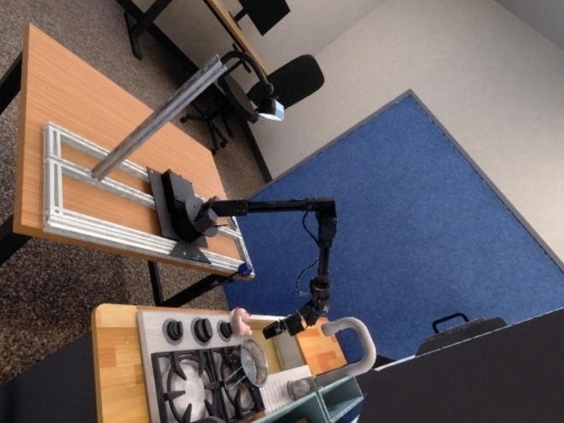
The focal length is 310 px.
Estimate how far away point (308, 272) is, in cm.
149.7
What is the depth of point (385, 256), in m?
1.33
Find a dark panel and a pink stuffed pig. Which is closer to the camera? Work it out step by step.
Dark panel: at (456, 327), depth ≈ 80.4 cm
Pink stuffed pig: at (241, 323), depth ≈ 72.0 cm
Compare the depths: 72.0 < 80.4
Answer: pink stuffed pig
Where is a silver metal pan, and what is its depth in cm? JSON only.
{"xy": [252, 365], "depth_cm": 67.2}
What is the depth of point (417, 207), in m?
1.31
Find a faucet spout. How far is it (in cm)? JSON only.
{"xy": [370, 350], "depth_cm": 73.7}
